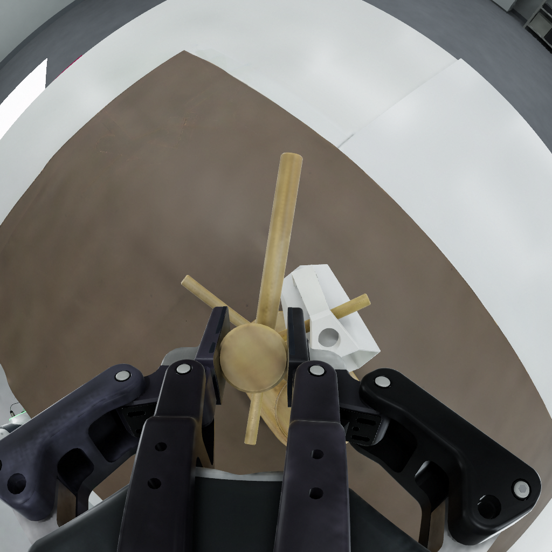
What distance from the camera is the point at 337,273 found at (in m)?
0.429

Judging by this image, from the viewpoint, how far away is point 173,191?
1.444ft

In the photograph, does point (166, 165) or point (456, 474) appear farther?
point (166, 165)

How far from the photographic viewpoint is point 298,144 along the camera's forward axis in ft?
1.495

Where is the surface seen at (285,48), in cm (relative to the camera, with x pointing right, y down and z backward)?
(2.2, -52.9, -50.7)

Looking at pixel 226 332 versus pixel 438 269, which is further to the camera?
pixel 438 269

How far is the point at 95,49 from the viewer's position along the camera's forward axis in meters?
0.520

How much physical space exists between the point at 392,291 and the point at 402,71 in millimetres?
535

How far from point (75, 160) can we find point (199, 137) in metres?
0.281

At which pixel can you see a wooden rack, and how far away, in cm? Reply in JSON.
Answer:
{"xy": [242, 356], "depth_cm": 9.3}

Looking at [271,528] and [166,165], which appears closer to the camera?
[271,528]

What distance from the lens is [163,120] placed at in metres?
0.465

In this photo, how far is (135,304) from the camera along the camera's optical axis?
0.409 metres

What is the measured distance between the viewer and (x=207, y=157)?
451 mm

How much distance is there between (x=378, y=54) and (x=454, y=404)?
0.791 m

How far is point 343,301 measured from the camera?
260 mm

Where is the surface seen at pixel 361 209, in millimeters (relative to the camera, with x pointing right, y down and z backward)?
(141, -109, -441)

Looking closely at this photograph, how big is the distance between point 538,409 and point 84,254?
1.003 m
